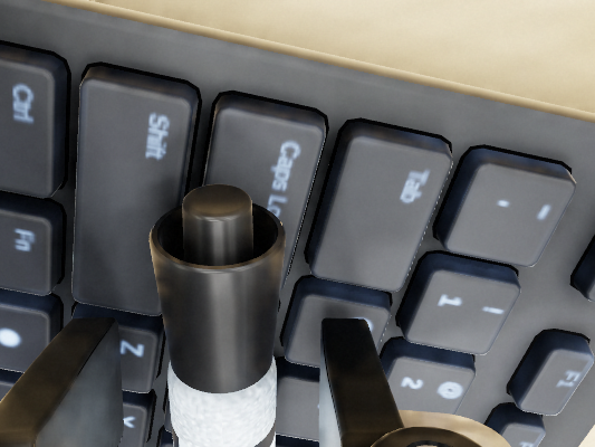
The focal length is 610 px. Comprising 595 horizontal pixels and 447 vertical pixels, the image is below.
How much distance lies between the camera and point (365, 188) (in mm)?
89

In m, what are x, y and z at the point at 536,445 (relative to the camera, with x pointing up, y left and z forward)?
(-0.042, -0.045, 0.118)

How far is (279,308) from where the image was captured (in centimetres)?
10.7

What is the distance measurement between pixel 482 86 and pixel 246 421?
0.068 m

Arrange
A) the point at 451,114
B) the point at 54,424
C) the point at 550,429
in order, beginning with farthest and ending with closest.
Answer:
the point at 550,429 → the point at 451,114 → the point at 54,424

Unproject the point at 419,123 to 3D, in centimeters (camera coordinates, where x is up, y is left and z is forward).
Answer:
(1.4, -1.7, 8.9)

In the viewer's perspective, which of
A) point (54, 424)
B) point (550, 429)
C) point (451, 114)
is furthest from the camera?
point (550, 429)

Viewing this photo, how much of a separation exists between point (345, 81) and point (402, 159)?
0.013 metres

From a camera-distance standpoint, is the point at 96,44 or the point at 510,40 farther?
the point at 510,40

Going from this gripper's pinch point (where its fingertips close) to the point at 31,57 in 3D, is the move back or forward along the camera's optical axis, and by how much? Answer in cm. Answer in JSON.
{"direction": "back", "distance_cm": 1.9}

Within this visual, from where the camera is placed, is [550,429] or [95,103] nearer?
[95,103]

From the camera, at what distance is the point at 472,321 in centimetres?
10.2

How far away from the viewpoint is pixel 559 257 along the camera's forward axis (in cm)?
10.1

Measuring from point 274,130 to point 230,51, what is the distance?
0.040 feet

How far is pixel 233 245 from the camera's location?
0.079 meters

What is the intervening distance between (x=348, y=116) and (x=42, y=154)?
44 millimetres

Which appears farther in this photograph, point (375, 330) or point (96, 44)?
point (375, 330)

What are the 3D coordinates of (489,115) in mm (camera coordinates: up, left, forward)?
(15, -27, 88)

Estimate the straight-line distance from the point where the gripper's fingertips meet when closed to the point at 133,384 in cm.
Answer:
2.1

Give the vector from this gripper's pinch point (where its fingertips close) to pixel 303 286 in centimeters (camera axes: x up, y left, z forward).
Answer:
(1.4, -1.4, 0.1)

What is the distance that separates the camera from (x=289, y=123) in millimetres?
84

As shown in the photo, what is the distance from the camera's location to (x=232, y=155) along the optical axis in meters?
0.087

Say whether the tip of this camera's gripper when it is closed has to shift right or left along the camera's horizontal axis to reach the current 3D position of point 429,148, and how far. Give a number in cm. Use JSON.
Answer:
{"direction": "right", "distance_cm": 3.1}

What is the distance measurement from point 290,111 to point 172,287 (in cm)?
2.9

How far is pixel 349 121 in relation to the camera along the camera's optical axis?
0.088m

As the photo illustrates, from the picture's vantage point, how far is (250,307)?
0.080 metres

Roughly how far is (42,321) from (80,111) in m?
0.040
